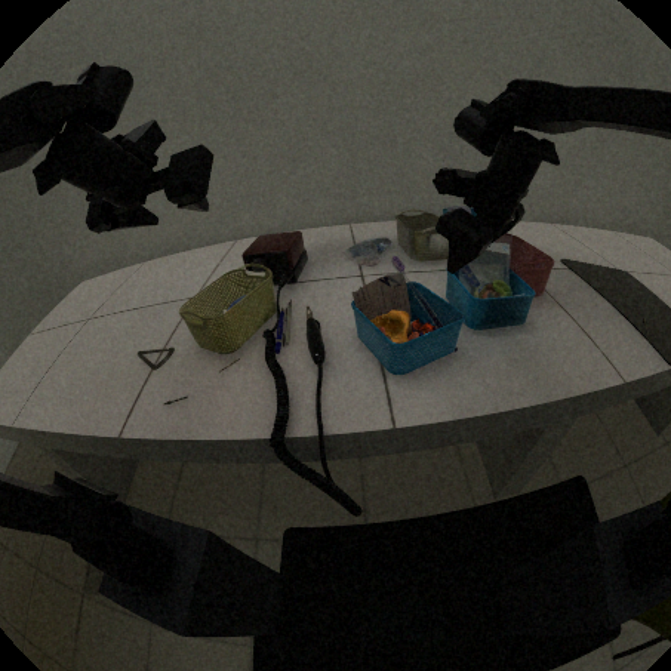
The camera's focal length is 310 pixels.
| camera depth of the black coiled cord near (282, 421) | 39.2 cm. |
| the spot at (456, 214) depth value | 31.5 cm. |
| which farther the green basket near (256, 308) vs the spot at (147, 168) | The green basket near (256, 308). |
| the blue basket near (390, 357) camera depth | 43.8 cm. |
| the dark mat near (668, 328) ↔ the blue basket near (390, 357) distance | 77.4 cm. |
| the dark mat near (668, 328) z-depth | 44.3 cm. |
